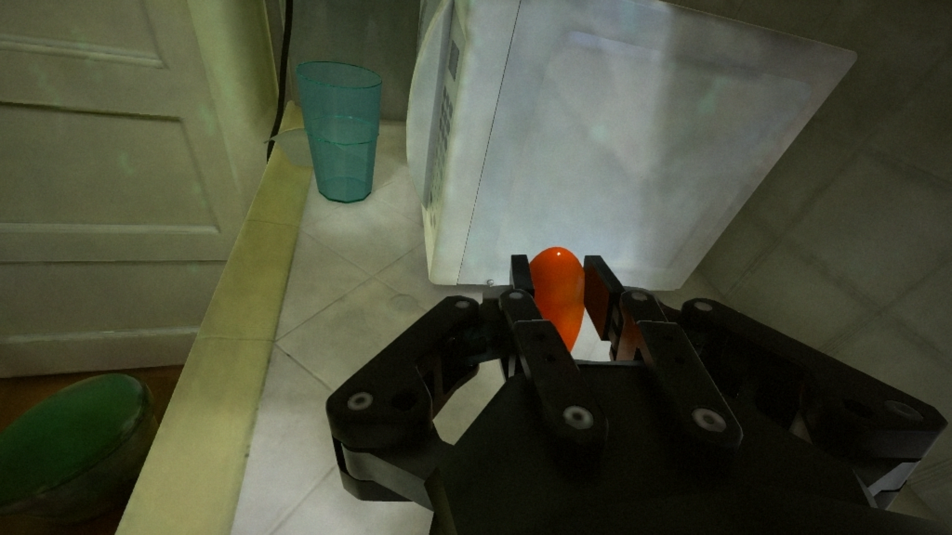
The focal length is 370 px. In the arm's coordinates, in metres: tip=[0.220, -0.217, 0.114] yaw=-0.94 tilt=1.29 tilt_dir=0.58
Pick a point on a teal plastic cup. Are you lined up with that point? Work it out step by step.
Teal plastic cup: pixel (340, 128)
Spot straight below the gripper: (483, 430)
Error right in the image ≈ -0.176 m
Error up in the image ≈ 0.256 m
Image right, in the arm's axes = (cos(yaw), sin(yaw)) = (cos(-0.94), sin(-0.94)) = (0.590, -0.808)
Image up, in the arm's axes = (-sin(yaw), cos(yaw)) = (0.808, 0.590)
Move = error right × image right + error up × image up = -0.176 × (0.590, -0.808) + 0.256 × (0.808, 0.590) = (0.103, 0.293) m
Target = tip + move = (0.220, -0.217) + (0.103, 0.293) = (0.323, 0.076) m
Length of the move = √(0.103² + 0.293²) = 0.311 m
Lined up (within 0.02 m)? 0.311 ≥ 0.02, so no
